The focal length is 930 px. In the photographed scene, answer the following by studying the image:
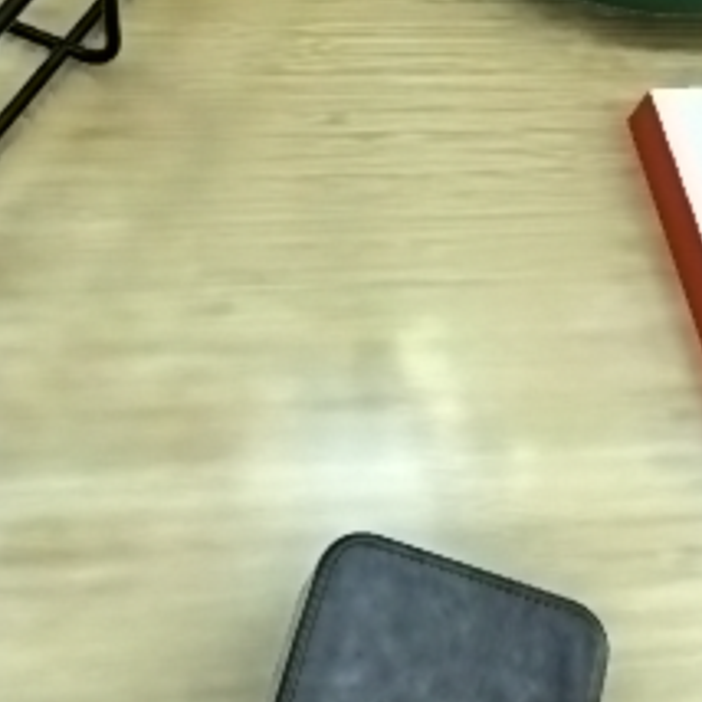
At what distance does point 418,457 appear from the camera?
19.7 centimetres

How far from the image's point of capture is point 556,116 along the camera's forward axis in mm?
246

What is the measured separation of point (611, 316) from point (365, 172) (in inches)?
2.75

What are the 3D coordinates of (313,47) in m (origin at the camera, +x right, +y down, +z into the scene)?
(-0.010, -0.082, 0.250)

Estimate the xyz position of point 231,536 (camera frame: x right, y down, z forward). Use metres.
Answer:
(-0.024, 0.037, 0.186)

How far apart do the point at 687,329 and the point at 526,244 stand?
0.04 meters

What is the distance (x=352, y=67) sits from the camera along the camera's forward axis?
0.25m

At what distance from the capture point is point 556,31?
0.855ft

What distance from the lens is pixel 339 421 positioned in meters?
0.20

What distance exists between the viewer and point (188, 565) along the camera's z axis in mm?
183

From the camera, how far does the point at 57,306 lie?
8.15 inches

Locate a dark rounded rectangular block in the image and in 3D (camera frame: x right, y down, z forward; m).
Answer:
[470, 690], at (0.019, 0.054, 0.148)

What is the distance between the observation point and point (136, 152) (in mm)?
229

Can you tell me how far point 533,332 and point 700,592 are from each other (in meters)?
0.07
